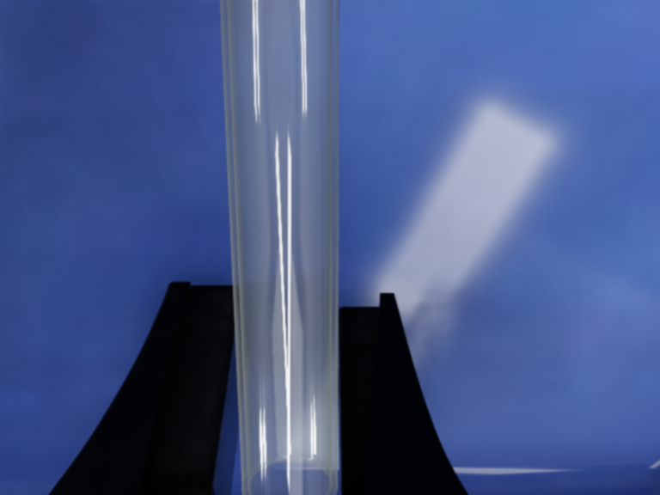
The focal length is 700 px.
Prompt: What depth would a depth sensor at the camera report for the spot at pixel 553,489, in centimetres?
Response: 16.9 centimetres

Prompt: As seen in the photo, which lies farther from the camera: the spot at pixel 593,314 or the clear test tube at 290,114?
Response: The spot at pixel 593,314

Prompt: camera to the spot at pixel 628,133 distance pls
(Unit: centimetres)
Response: 14.4 centimetres

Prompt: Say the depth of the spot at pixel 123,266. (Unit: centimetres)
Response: 15.2 centimetres

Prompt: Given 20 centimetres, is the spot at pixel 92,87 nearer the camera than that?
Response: Yes

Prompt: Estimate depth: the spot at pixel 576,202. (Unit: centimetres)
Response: 14.8 centimetres

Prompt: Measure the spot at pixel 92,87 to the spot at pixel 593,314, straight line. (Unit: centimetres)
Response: 11.8 centimetres

